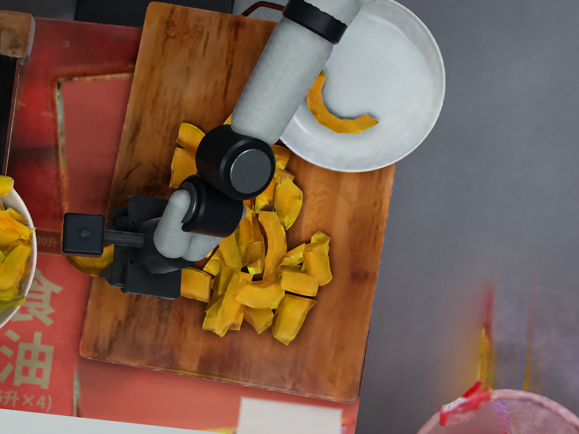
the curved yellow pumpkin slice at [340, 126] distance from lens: 8.8 feet.
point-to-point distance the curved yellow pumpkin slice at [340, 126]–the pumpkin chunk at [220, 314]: 0.8 feet.
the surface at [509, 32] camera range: 11.1 feet.
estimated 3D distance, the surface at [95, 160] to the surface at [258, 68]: 1.1 feet.
